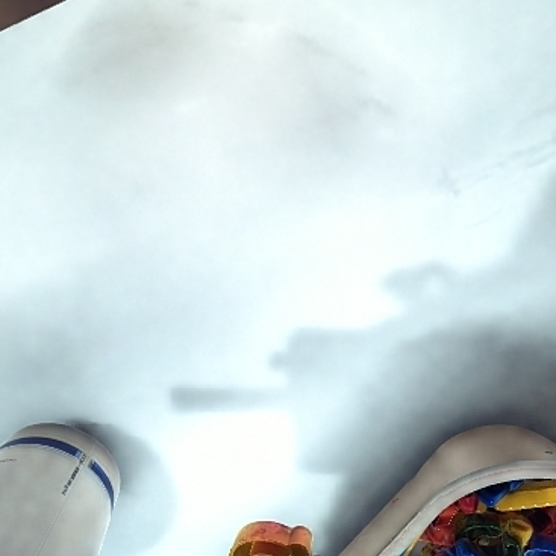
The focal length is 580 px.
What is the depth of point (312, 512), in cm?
24.5
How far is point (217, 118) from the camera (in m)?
0.187
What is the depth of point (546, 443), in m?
0.205
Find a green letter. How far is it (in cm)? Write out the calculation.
Pixel: (481, 523)
Endpoints: (454, 529), (501, 523)
Span in pixels = sqrt((501 - 454)^2 + (529 - 523)^2) = 47 px
Actual span: about 1.7 cm
Depth = focal length * actual span / span in pixels = 580 * 1.7 / 47 = 21.0 cm
